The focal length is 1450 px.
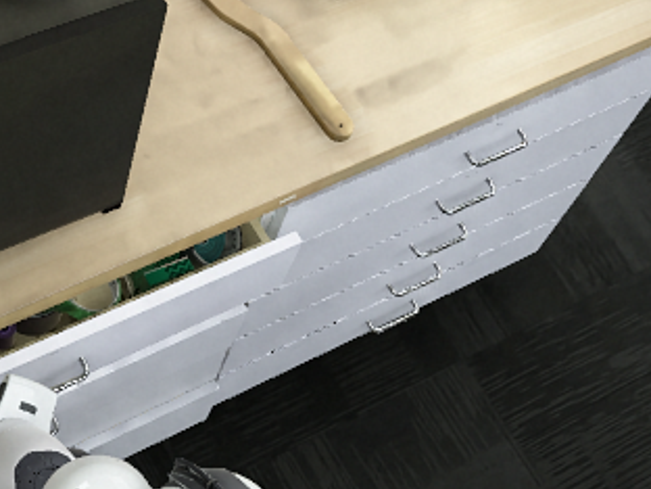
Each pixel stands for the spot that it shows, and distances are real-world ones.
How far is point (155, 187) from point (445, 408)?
1.120 metres

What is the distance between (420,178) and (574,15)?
0.338 metres

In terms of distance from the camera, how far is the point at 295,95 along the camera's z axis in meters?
2.019

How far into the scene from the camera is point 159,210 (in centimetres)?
187.8

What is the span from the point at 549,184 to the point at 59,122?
3.910 ft

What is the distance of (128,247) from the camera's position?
6.038 feet

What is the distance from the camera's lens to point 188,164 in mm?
1923

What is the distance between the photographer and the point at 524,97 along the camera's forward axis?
2.139 m

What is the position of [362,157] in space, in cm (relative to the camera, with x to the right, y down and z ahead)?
(4.9, -11.8, 199.3)

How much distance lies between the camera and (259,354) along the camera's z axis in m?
2.476

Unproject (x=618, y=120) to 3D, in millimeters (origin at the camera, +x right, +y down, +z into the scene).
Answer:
(489, -207, 2472)

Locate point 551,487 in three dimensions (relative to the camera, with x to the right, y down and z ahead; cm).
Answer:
(43.4, 46.7, 280.8)

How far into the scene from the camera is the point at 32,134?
5.202ft

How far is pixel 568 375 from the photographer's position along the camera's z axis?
2.940m

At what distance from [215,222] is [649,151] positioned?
1.637m

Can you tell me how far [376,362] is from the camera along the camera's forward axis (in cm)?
285.2
